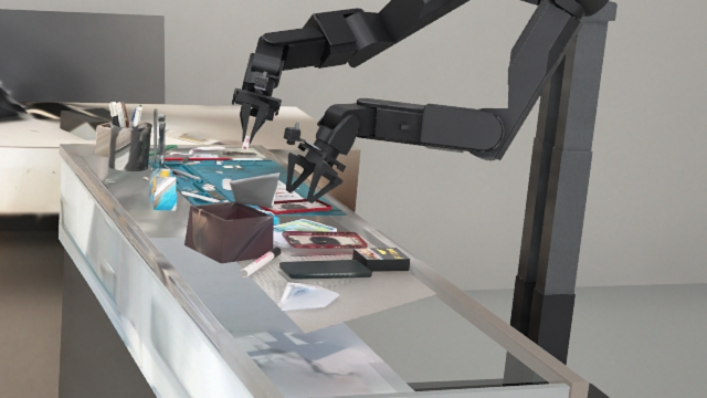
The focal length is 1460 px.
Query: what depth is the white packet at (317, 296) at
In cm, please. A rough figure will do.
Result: The camera is 243 centimeters from the white packet at (317, 296).
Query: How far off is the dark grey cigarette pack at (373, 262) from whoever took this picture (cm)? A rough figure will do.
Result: Somewhere near 261 centimeters.
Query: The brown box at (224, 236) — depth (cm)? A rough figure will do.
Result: Somewhere near 258 centimeters.
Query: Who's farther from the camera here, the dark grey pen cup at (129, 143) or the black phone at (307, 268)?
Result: That would be the dark grey pen cup.
